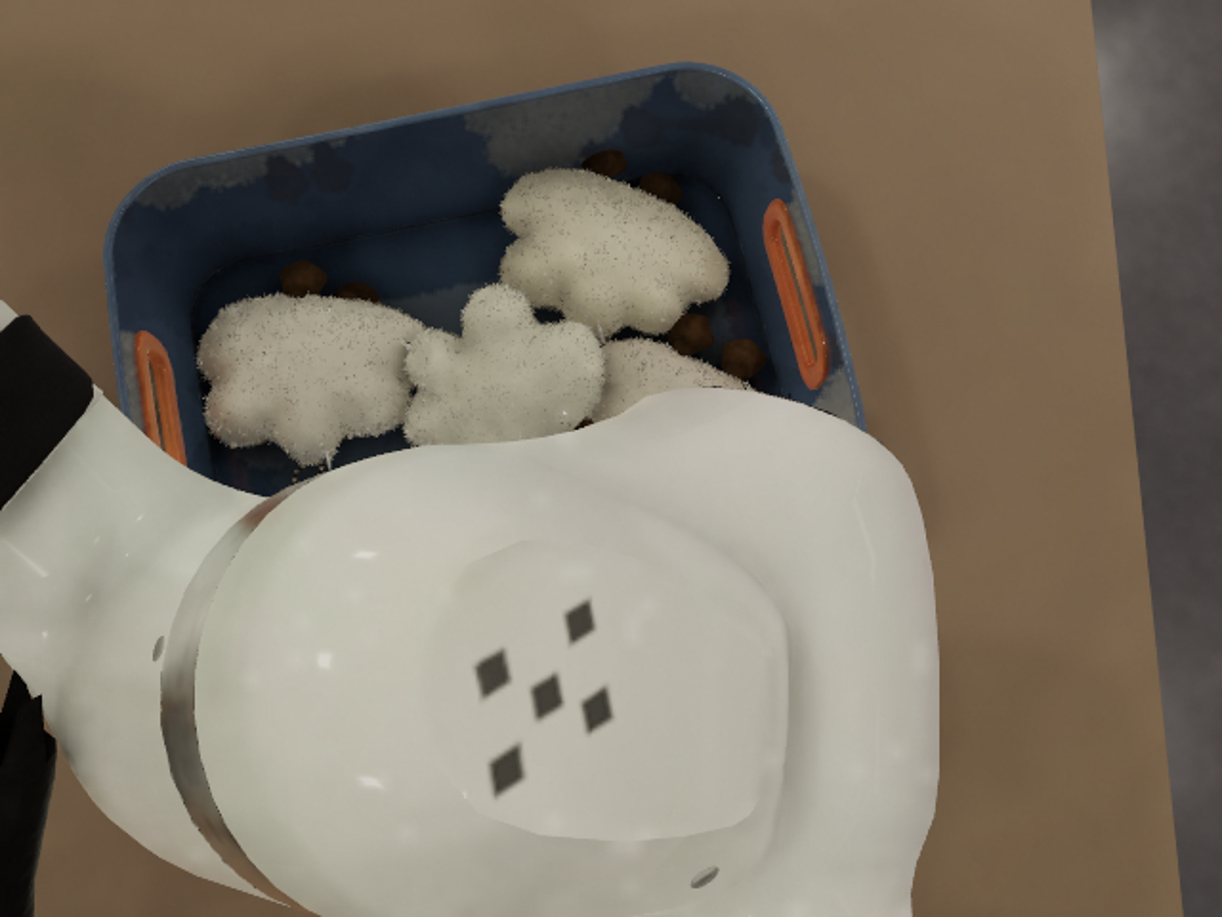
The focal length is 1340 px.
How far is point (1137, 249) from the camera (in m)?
1.610
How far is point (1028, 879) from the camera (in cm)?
57.5
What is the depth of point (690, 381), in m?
0.574
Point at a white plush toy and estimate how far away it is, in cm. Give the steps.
Location: (277, 350)
Edge pixels: (267, 444), (353, 283)
Span in pixels = sqrt((353 - 267)^2 + (444 - 283)^2) = 183 px
Real span ≈ 8.4 cm
Depth = focal length * real span / span in pixels = 1340 * 8.4 / 183 = 61.5 cm
